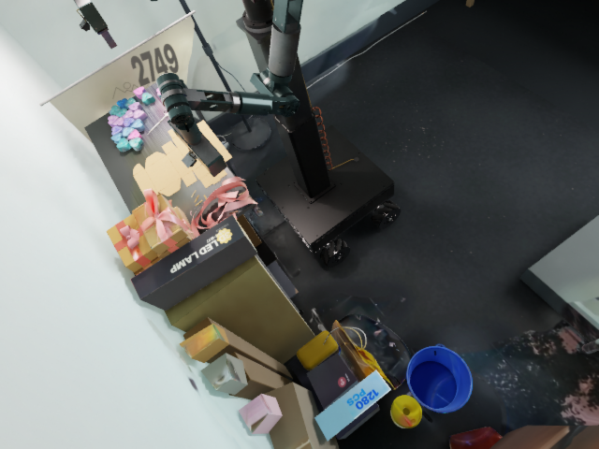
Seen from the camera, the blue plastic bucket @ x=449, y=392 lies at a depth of 5.8ft.
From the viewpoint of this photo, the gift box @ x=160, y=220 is 3.1ft away.
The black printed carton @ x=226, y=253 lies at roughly 3.3ft from the camera.
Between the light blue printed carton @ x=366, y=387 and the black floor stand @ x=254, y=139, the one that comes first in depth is the light blue printed carton.
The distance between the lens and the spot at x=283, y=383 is 5.4ft.
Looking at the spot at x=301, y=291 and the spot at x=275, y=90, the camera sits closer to the spot at x=275, y=90.
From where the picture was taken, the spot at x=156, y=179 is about 4.0ft away.
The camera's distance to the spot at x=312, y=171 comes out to 6.2ft.
